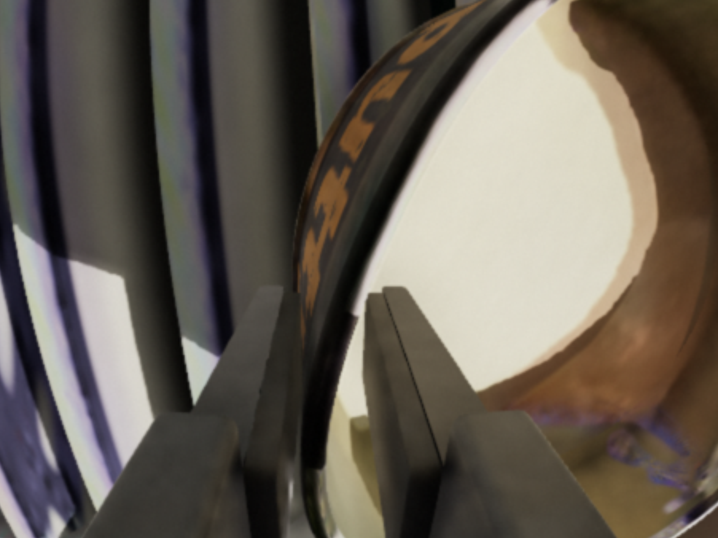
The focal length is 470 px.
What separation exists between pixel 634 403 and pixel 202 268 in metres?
0.14

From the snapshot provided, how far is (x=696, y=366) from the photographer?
0.14m

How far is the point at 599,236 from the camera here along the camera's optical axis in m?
0.11

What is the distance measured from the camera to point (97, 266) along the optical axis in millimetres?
117

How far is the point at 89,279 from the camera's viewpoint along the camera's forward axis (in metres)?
0.12

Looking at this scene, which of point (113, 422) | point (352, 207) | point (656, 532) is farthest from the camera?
point (113, 422)

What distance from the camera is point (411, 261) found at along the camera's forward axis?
9.8 centimetres

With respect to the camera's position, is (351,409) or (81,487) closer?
(351,409)

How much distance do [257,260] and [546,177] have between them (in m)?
0.08

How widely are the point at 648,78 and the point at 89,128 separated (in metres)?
0.15

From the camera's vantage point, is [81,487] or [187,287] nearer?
[187,287]

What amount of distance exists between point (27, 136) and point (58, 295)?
43 millimetres

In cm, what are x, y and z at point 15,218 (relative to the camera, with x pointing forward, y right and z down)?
(10.0, -9.0, -1.4)

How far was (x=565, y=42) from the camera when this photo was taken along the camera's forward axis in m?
0.09

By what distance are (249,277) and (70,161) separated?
5.9 cm

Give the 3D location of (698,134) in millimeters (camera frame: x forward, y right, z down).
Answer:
(111, 100, -39)

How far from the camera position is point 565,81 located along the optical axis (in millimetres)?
96

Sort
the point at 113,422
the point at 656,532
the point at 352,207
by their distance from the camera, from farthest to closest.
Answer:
the point at 113,422 > the point at 656,532 > the point at 352,207

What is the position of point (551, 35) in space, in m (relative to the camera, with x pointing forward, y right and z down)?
(0.092, 0.044, -0.052)

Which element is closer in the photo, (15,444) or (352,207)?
(352,207)

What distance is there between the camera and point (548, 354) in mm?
119

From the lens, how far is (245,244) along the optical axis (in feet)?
0.41

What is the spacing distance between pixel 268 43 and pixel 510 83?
0.07 metres
